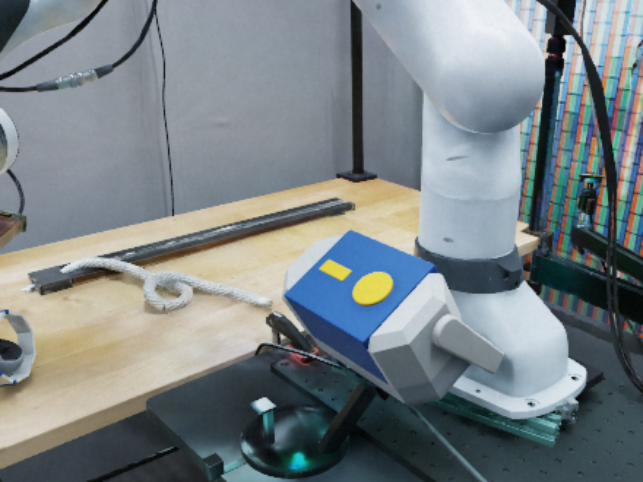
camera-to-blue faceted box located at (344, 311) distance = 0.569 m
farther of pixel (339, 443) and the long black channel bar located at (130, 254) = the long black channel bar located at (130, 254)
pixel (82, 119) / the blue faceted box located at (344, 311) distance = 1.056 m
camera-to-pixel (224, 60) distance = 1.563 m
